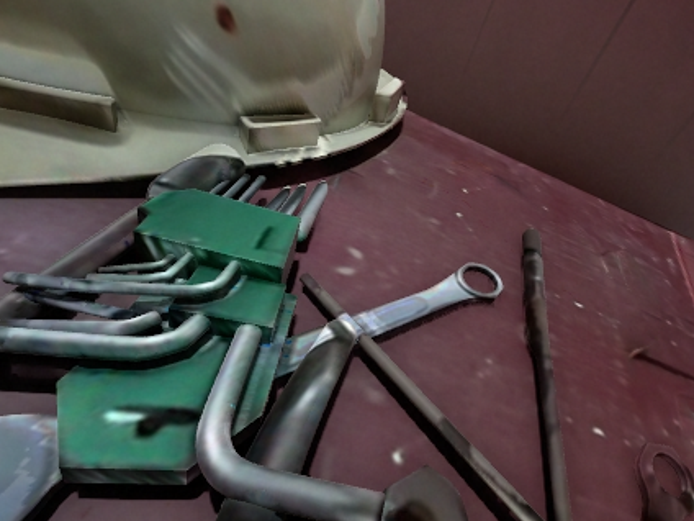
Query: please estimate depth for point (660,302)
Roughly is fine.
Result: It's roughly 20 centimetres from the lens.
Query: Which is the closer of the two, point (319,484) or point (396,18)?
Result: That's point (319,484).
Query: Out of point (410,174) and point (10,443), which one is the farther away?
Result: Point (410,174) is deeper.
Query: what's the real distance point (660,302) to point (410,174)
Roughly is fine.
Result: My estimate is 18 centimetres.
